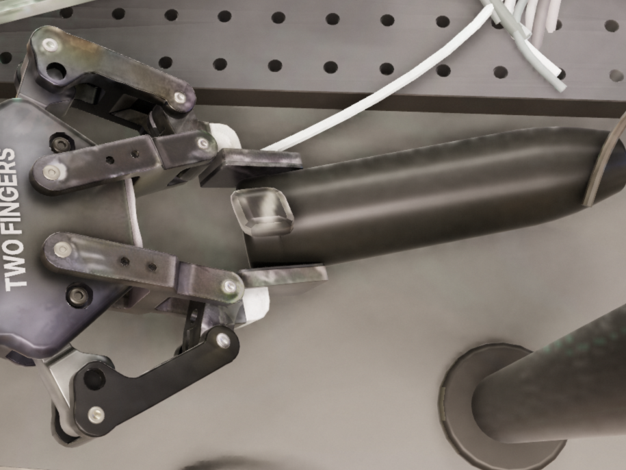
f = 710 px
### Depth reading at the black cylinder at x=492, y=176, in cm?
I'd say 26.5cm.

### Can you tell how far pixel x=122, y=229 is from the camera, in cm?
Close to 22.8cm.

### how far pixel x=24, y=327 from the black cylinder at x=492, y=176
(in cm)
approx 16.9cm

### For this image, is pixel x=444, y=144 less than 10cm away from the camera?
no

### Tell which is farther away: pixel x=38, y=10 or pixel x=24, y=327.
Pixel x=38, y=10, by depth.

